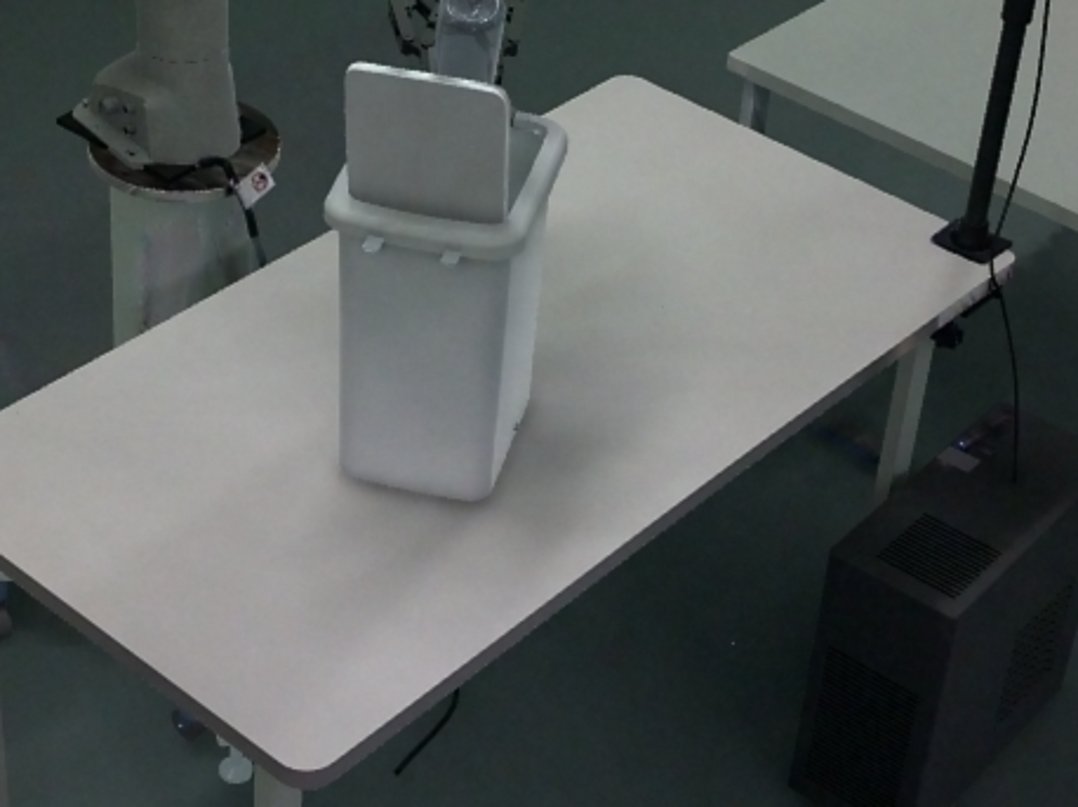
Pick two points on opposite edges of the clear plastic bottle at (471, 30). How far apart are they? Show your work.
Real size ≈ 6.1 cm
Endpoints: (435, 25), (501, 35)
Size in the image = √((501 − 435)² + (35 − 25)²) = 67 px
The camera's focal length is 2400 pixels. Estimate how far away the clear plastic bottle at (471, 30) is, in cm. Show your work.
Distance from the camera = focal length × real size / size in the image = 2400 × 6.1 / 67 = 218.5 cm
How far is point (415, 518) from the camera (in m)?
2.418
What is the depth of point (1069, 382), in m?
3.923
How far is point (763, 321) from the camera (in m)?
2.730
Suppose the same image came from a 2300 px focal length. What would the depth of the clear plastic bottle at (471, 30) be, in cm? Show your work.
Distance from the camera = focal length × real size / size in the image = 2300 × 6.1 / 67 = 209.4 cm
